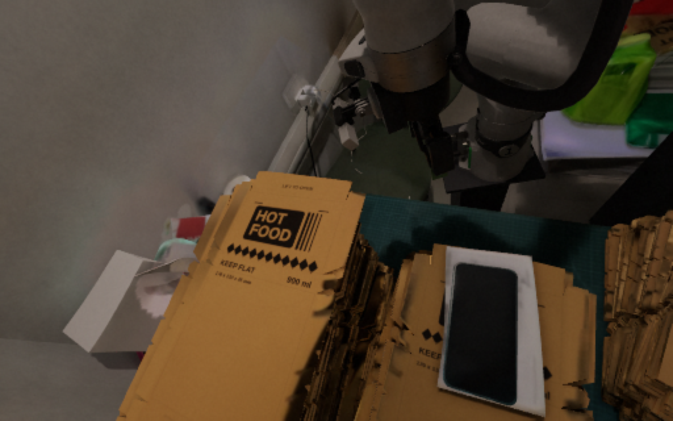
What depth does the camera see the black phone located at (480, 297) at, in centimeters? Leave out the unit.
39.0
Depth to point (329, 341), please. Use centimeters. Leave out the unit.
37.4
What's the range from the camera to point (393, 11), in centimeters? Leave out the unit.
23.7
